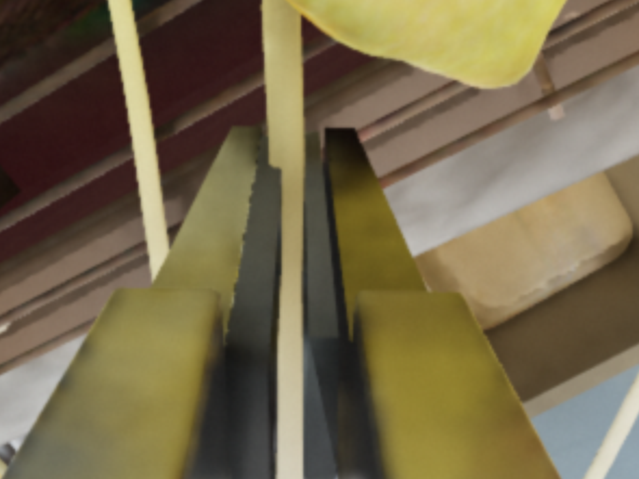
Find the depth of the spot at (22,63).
About 11.1in.
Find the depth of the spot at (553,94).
About 4.9in.
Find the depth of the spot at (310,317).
About 1.5in.
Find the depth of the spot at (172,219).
About 5.8in.
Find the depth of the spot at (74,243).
About 5.9in.
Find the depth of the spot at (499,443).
About 1.0in.
